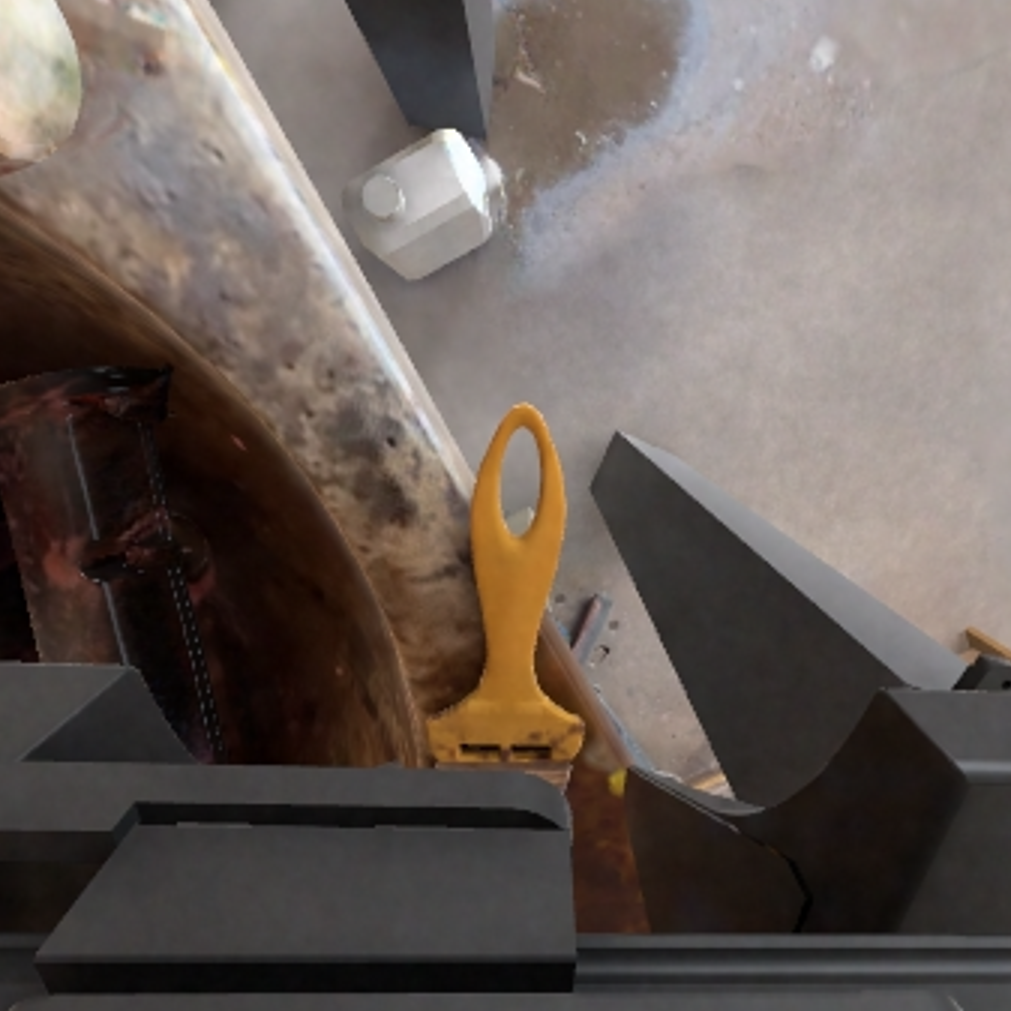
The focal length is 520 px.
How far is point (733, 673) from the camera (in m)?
0.408
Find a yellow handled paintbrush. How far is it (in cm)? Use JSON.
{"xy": [478, 718], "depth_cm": 24.5}
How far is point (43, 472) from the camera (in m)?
0.327
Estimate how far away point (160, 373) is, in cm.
36.7
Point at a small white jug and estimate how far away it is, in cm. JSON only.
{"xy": [430, 187], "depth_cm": 71.0}
